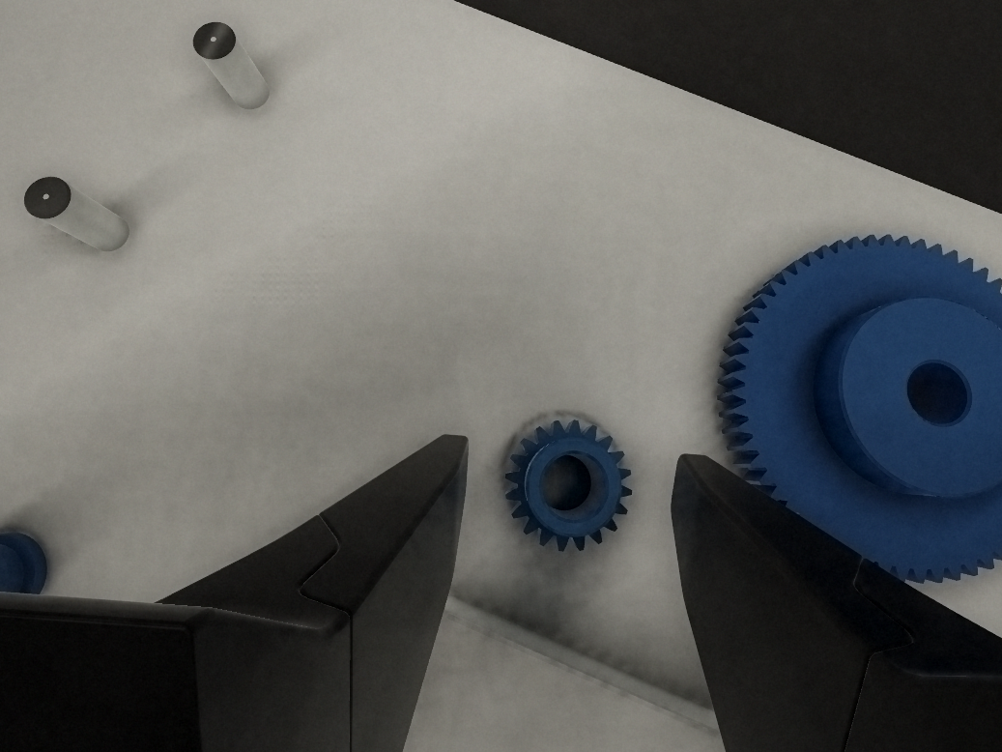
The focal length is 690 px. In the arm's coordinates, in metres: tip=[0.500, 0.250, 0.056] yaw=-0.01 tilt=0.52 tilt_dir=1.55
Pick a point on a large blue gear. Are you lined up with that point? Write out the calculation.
Large blue gear: at (967, 430)
Where the gripper would land: (560, 475)
Gap right in the image ≈ 0.065 m
Gap up in the image ≈ 0.012 m
Image right, in the arm's axes = (cos(yaw), sin(yaw)) = (cos(-0.01), sin(-0.01)) = (1.000, -0.010)
Image up, in the arm's axes = (-sin(yaw), cos(yaw)) = (0.010, 1.000)
Move = gap right * image right + gap up * image up = 0.065 * (1.000, -0.010) + 0.012 * (0.010, 1.000) = (0.065, 0.011) m
New position = tip + move = (0.500, 0.250) + (0.065, 0.011) = (0.565, 0.261) m
Length of the move = sqrt(0.065^2 + 0.011^2) = 0.066 m
Lined up (within 0.02 m)? 0.066 >= 0.02, so no
